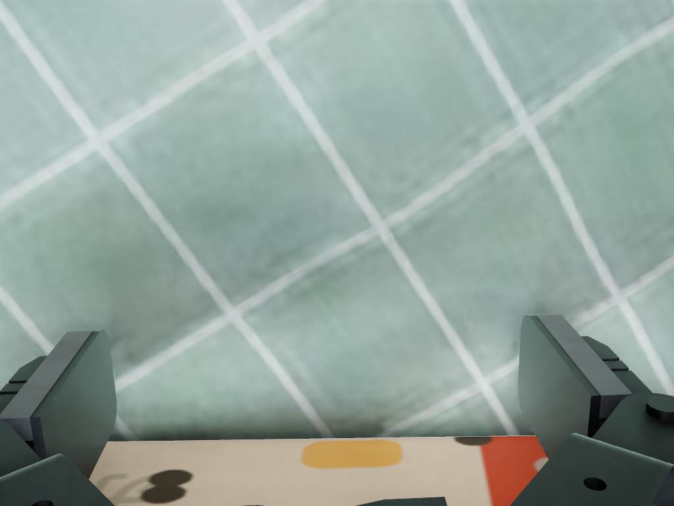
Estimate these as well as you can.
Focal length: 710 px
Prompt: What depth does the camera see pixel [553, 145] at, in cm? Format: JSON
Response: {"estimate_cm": 15.4}

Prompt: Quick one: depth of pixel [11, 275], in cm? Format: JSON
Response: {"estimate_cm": 15.4}

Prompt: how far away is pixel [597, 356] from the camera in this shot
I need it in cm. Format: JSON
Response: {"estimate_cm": 12.4}

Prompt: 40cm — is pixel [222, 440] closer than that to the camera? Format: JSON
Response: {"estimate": true}

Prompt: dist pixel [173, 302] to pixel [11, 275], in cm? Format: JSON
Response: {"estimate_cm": 3.5}

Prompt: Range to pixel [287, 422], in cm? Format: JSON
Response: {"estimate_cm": 16.9}

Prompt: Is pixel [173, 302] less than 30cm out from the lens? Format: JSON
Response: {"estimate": true}

